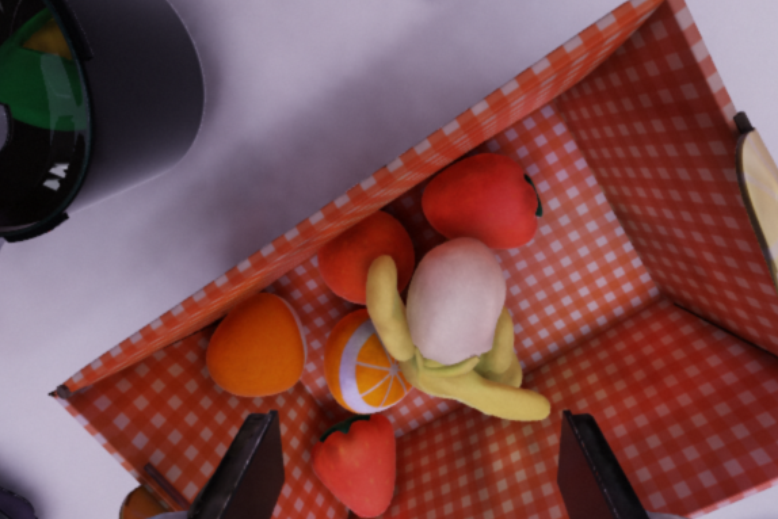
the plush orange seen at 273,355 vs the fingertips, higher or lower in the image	higher
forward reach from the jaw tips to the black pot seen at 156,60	3.5 inches
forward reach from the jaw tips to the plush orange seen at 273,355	3.5 inches
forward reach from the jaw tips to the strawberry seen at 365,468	3.5 inches
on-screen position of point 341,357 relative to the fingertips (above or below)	above
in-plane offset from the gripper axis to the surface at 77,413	left 5.3 inches, down 1.4 inches
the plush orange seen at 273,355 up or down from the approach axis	down
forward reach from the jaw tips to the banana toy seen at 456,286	2.4 inches
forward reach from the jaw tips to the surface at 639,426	2.9 inches
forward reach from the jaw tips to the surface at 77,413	1.9 inches
